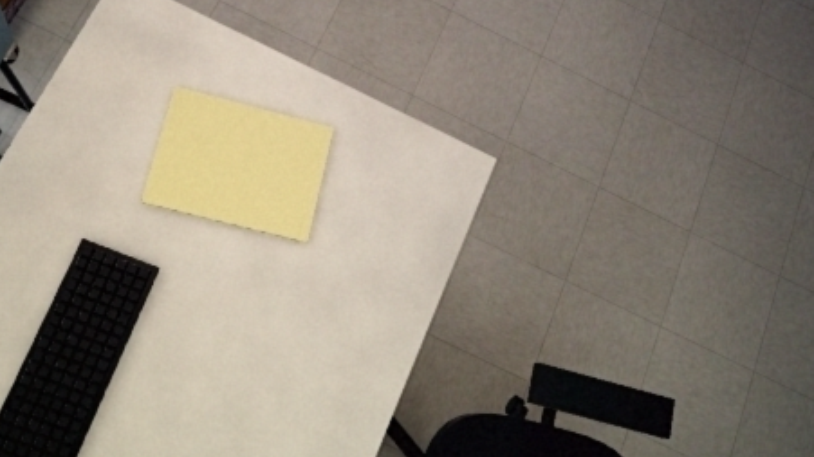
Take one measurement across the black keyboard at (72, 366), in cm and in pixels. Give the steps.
Physical size ≈ 13.0 cm
Edges: (30, 348), (109, 383)
Apparent size = √((109 − 30)² + (383 − 348)²) = 86 px
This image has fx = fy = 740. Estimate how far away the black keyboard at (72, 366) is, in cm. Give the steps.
Depth = focal length × physical size / apparent size = 740 × 13.0 / 86 = 111.9 cm
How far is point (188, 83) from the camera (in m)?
1.276
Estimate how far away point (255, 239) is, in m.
1.235
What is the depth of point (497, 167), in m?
2.129
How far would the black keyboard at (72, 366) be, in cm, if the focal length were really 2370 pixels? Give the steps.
Depth = focal length × physical size / apparent size = 2370 × 13.0 / 86 = 358.3 cm
